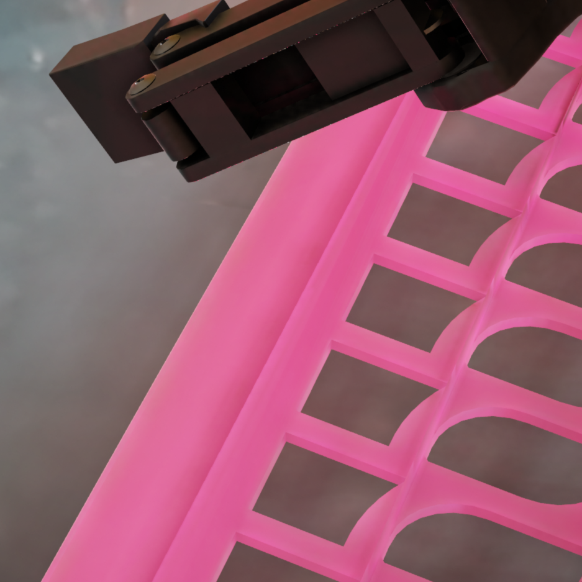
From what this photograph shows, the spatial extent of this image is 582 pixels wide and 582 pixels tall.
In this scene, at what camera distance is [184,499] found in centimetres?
44.2

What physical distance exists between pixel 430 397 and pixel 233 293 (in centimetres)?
5.5

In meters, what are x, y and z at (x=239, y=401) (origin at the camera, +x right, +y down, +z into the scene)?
(-0.012, 0.025, 0.460)

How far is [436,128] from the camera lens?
52.4cm

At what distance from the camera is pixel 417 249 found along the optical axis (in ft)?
1.63

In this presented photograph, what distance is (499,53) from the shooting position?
25.4 centimetres

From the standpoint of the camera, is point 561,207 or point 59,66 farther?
point 561,207

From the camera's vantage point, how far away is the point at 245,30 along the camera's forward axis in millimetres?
268

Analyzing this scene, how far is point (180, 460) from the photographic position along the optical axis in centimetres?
44.9

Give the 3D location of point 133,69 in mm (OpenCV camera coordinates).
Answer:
(-23, -32, 289)

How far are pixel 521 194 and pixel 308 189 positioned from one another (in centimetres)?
5.4

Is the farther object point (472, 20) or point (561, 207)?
point (561, 207)

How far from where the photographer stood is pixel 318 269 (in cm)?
48.0

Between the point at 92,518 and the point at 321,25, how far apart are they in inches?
8.06

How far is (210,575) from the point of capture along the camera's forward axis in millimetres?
429

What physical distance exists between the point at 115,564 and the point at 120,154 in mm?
149

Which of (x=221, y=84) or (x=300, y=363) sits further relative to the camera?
(x=300, y=363)
